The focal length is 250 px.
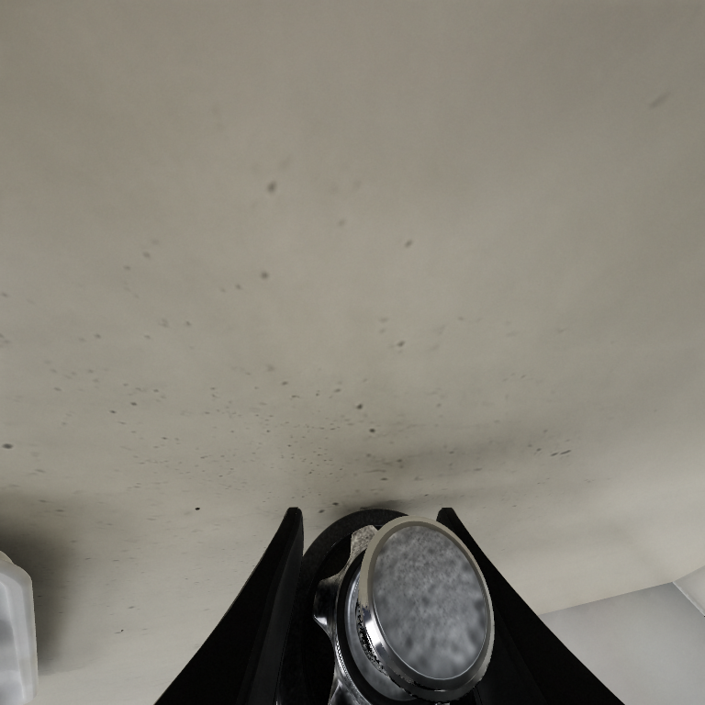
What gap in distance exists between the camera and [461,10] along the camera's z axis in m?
0.050

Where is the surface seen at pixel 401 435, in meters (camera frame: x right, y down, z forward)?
(0.023, 0.039, 0.116)

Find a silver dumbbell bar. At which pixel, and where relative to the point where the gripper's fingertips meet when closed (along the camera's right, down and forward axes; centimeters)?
(411, 598), offset (0.3, -3.3, -6.2)

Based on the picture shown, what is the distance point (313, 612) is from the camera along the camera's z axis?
85mm

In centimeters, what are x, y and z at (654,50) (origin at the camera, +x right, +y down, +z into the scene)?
(7.1, -7.1, 5.8)

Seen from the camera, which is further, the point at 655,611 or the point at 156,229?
the point at 655,611

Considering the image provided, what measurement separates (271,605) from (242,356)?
2.80 inches

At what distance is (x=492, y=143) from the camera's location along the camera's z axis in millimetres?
62

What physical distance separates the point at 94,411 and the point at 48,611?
0.181 metres

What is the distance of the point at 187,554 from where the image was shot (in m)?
0.141

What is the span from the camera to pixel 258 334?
7.9cm

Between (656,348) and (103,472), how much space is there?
245 millimetres

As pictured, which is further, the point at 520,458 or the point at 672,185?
the point at 520,458

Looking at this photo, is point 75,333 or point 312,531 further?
point 312,531

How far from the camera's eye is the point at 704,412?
15.1 centimetres

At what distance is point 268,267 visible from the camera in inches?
2.71

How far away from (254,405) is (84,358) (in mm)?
51

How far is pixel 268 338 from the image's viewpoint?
0.080m
